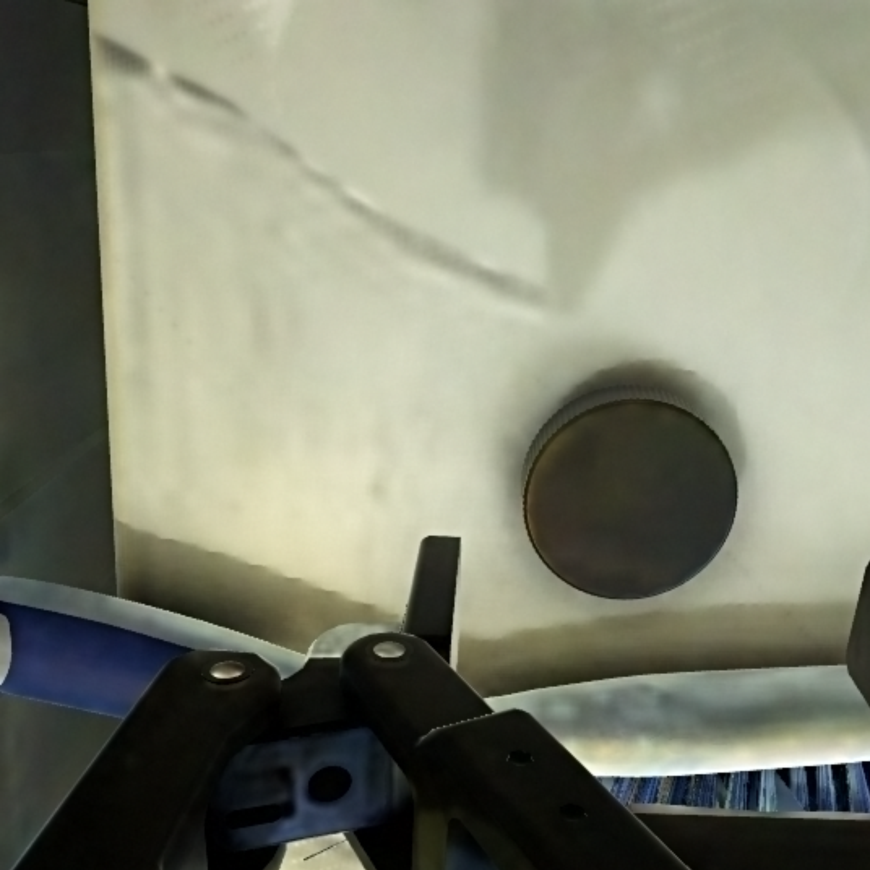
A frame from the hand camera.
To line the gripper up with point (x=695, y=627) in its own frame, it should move 23mm to the right and 47mm down.
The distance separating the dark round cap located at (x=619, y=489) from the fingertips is 58mm.
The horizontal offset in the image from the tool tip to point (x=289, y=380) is 77mm to the left.
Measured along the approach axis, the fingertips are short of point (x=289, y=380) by 68mm.
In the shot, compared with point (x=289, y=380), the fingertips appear lower.
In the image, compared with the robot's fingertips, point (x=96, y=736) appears lower.
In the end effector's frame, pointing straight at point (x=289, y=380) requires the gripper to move up.
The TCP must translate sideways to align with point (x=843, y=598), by 61mm to the right.
